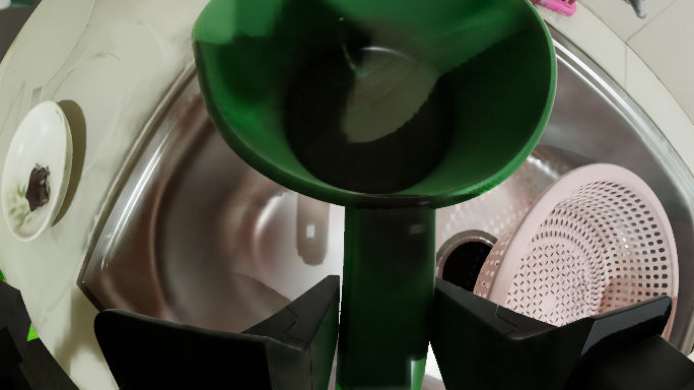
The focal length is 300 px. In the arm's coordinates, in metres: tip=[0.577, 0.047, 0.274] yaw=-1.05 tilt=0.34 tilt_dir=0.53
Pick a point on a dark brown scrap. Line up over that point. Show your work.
Dark brown scrap: pixel (36, 198)
Going straight down, the gripper lands at: (356, 257)
Offset right in the picture ≈ -0.272 m
Offset up in the picture ≈ 0.032 m
Picture right, in the arm's axes = (cos(yaw), sin(yaw)) = (cos(-1.05), sin(-1.05)) = (0.498, -0.867)
Picture up, in the arm's axes = (-sin(yaw), cos(yaw)) = (0.867, 0.498)
Move = offset right × picture right + offset up × picture up = -0.272 × (0.498, -0.867) + 0.032 × (0.867, 0.498) = (-0.108, 0.252) m
Goal = tip + move = (0.577, 0.047) + (-0.108, 0.252) = (0.469, 0.299) m
Length of the move = √((-0.108)² + 0.252²) = 0.274 m
Lined up already (within 0.02 m)? 0.274 ≥ 0.02, so no
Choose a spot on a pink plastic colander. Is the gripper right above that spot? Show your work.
Pink plastic colander: pixel (516, 241)
Going straight down, the gripper lands at: (356, 257)
Offset right in the picture ≈ 0.109 m
Offset up in the picture ≈ 0.017 m
Picture right, in the arm's axes = (cos(yaw), sin(yaw)) = (cos(-1.05), sin(-1.05)) = (0.498, -0.867)
Picture up, in the arm's axes = (-sin(yaw), cos(yaw)) = (0.867, 0.498)
Move = offset right × picture right + offset up × picture up = 0.109 × (0.498, -0.867) + 0.017 × (0.867, 0.498) = (0.069, -0.086) m
Goal = tip + move = (0.577, 0.047) + (0.069, -0.086) = (0.646, -0.039) m
Length of the move = √(0.069² + (-0.086)²) = 0.110 m
Lined up (within 0.02 m)? 0.110 ≥ 0.02, so no
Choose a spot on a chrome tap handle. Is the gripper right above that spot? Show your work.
Chrome tap handle: pixel (633, 3)
Going straight down, the gripper lands at: (356, 257)
Offset right in the picture ≈ 0.143 m
Offset up in the picture ≈ 0.138 m
Picture right, in the arm's axes = (cos(yaw), sin(yaw)) = (cos(-1.05), sin(-1.05)) = (0.498, -0.867)
Picture up, in the arm's axes = (-sin(yaw), cos(yaw)) = (0.867, 0.498)
Move = offset right × picture right + offset up × picture up = 0.143 × (0.498, -0.867) + 0.138 × (0.867, 0.498) = (0.191, -0.055) m
Goal = tip + move = (0.577, 0.047) + (0.191, -0.055) = (0.768, -0.008) m
Length of the move = √(0.191² + (-0.055)²) = 0.199 m
Lined up (within 0.02 m)? 0.199 ≥ 0.02, so no
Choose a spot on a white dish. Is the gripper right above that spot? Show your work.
White dish: pixel (35, 149)
Going straight down, the gripper lands at: (356, 257)
Offset right in the picture ≈ -0.302 m
Offset up in the picture ≈ 0.077 m
Picture right, in the arm's axes = (cos(yaw), sin(yaw)) = (cos(-1.05), sin(-1.05)) = (0.498, -0.867)
Picture up, in the arm's axes = (-sin(yaw), cos(yaw)) = (0.867, 0.498)
Move = offset right × picture right + offset up × picture up = -0.302 × (0.498, -0.867) + 0.077 × (0.867, 0.498) = (-0.084, 0.300) m
Goal = tip + move = (0.577, 0.047) + (-0.084, 0.300) = (0.493, 0.347) m
Length of the move = √((-0.084)² + 0.300²) = 0.312 m
Lined up (within 0.02 m)? 0.312 ≥ 0.02, so no
